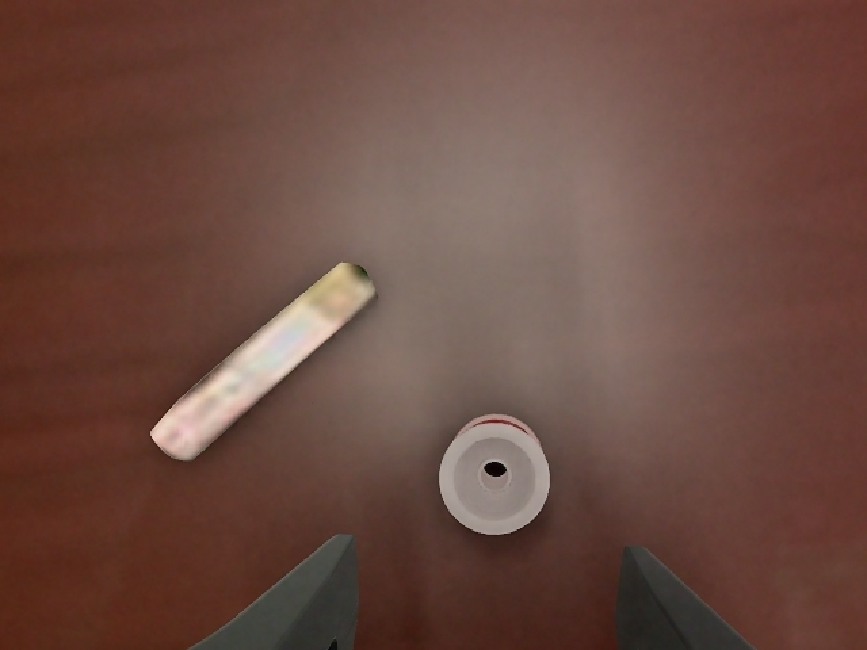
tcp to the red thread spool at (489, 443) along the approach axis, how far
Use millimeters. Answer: 48 millimeters or so.
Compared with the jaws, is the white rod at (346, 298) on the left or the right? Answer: It's left for the white rod at (346, 298).
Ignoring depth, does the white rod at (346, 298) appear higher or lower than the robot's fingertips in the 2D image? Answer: In the 2D image, the white rod at (346, 298) appears higher than the robot's fingertips.
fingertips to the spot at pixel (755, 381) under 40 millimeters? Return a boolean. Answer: False
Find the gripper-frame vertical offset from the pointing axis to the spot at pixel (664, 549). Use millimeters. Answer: Move 42 millimeters down.
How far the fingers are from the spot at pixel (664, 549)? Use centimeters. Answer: About 8.1 centimeters straight-line.
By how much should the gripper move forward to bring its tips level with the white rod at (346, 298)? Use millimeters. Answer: Something like 76 millimeters.
